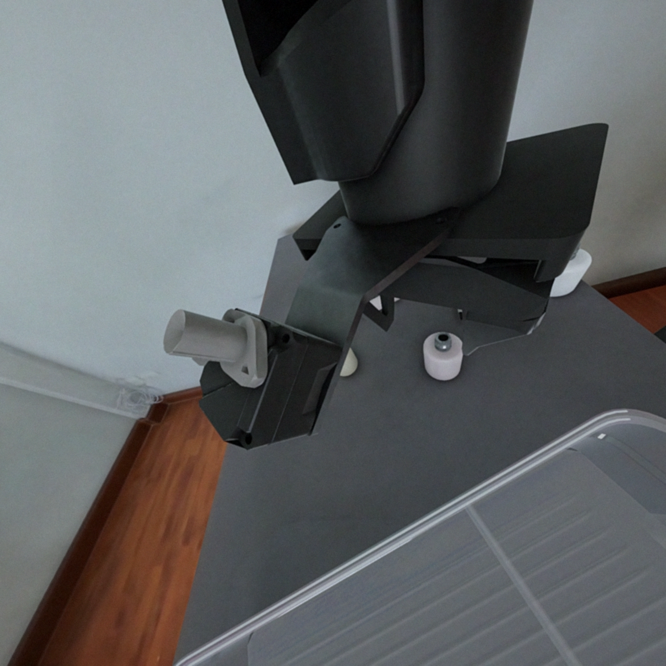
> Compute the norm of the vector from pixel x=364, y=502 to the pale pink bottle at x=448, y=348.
About 14.0 centimetres
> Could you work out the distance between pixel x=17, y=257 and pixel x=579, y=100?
About 145.8 centimetres
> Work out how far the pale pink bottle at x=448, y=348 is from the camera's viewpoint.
About 17.1 centimetres
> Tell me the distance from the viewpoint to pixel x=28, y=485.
About 91.2 centimetres
